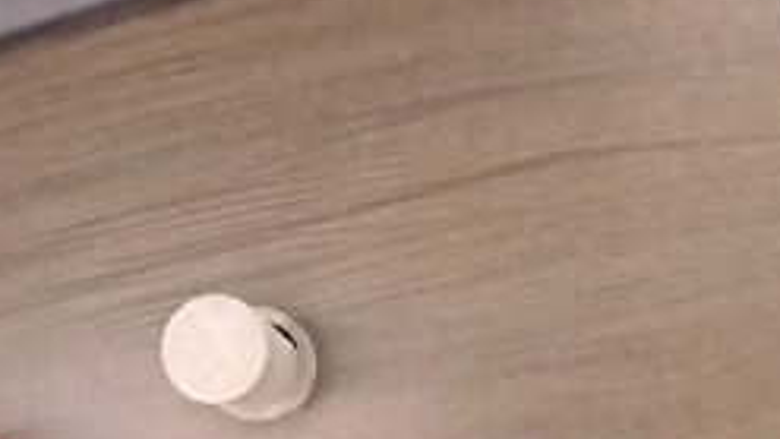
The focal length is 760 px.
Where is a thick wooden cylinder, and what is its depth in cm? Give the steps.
Location: (225, 367)
Edges: (192, 399), (262, 318)
Apparent size = √((262 − 192)² + (399 − 318)²) = 107 px
Physical size ≈ 2.8 cm
Depth = focal length × physical size ÷ apparent size = 760 × 2.8 ÷ 107 = 19.9 cm
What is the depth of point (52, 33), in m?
0.315
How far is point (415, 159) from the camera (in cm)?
30.1
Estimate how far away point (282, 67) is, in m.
0.307
